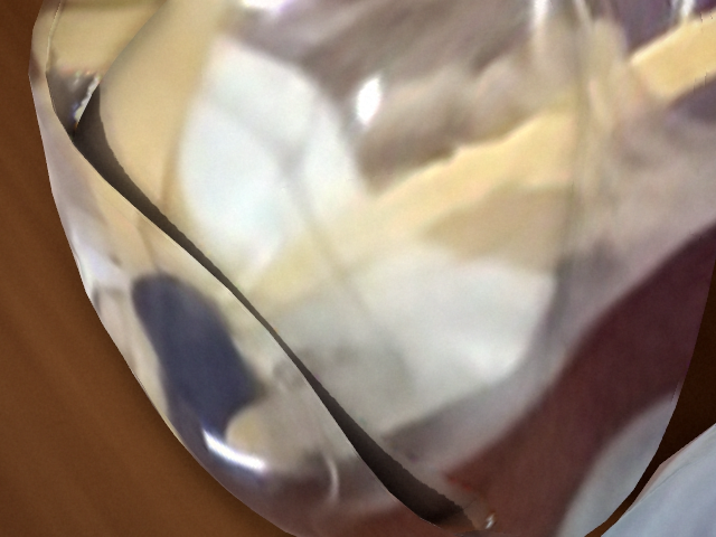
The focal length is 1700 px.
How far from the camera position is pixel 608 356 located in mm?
265

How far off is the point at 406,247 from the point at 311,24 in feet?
0.168

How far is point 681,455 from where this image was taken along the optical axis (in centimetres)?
28.7

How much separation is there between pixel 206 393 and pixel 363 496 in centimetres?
4.0

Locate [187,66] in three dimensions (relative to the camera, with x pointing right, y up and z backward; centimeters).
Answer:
(-3.0, 3.6, -30.1)

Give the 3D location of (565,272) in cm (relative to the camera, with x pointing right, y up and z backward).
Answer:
(3.4, -0.1, -27.8)

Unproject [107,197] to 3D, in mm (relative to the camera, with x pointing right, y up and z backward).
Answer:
(-44, 12, -297)

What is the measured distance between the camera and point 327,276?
0.941 ft

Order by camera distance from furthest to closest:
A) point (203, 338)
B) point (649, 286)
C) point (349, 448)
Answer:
1. point (203, 338)
2. point (349, 448)
3. point (649, 286)

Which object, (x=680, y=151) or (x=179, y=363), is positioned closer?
(x=680, y=151)

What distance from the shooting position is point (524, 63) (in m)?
0.299

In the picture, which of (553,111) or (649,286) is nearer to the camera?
(649,286)

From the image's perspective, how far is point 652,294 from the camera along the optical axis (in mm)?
260

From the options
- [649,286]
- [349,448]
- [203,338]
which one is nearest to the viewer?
[649,286]

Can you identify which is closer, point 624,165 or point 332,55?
point 624,165

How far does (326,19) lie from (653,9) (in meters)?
0.061

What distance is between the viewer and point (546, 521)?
270 mm

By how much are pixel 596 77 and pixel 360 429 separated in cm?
7.2

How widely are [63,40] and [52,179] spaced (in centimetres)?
3.1

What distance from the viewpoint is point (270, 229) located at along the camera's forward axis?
0.965 ft

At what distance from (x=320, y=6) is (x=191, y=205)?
44 millimetres

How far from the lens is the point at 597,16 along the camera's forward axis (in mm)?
298

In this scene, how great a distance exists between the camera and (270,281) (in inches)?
11.54
